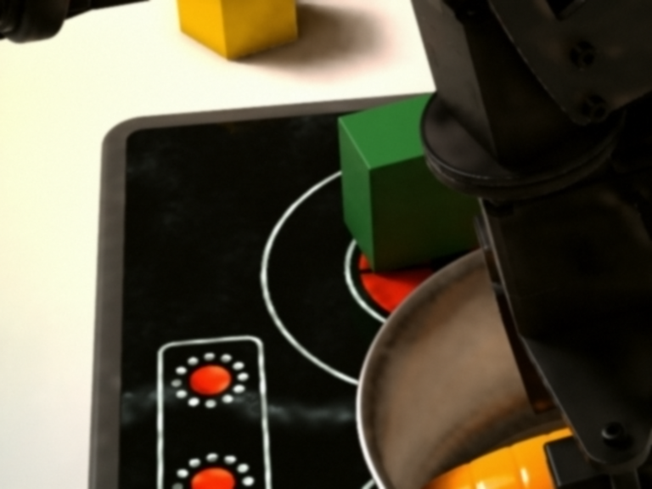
distance camera to the spot at (512, 477):
41.4 cm
camera proximity the spot at (471, 290) vs the spot at (626, 380):
The spot at (626, 380)
camera-to-spot at (272, 377) distance:
49.2 cm
camera distance the spot at (115, 22) minus the spot at (531, 55):
31.6 cm
